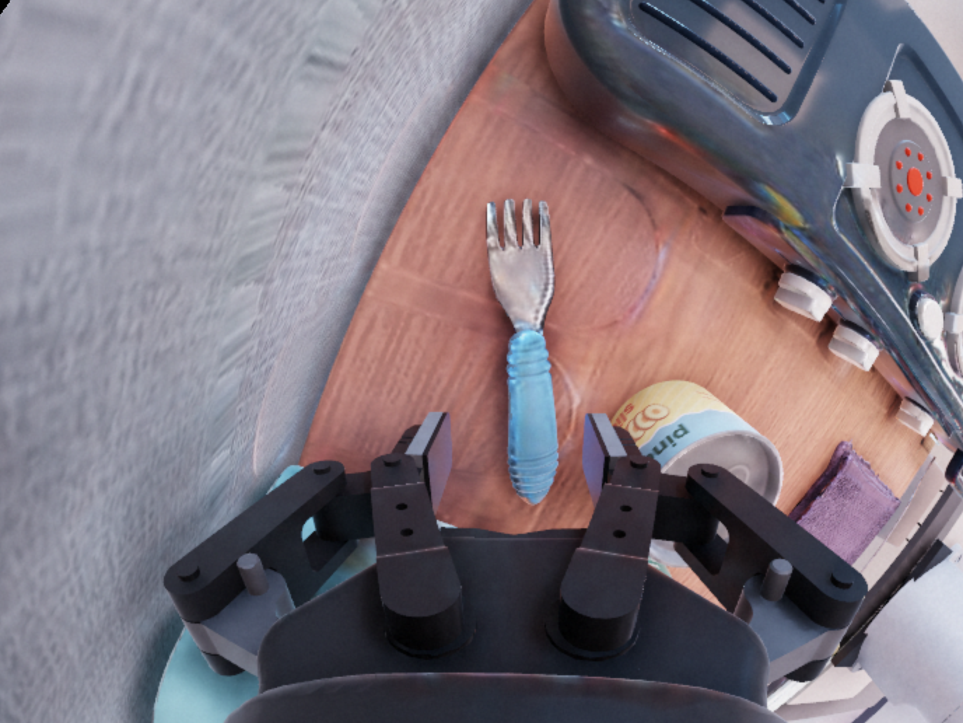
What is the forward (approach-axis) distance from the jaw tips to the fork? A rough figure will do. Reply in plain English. Looks like 1 inch.
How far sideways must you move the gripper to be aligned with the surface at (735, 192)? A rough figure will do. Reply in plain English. Estimate: 3 inches to the right.
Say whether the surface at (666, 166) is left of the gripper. No
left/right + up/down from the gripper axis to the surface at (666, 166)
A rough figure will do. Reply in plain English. Move 2 inches to the right and 4 inches up.
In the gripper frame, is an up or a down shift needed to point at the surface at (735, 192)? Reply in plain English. For pointing at the surface at (735, 192), the required vertical shift in the gripper's frame is up.
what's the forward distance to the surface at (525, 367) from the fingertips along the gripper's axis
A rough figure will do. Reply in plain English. It's 1 inch.
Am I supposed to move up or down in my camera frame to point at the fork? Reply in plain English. The gripper should go up.
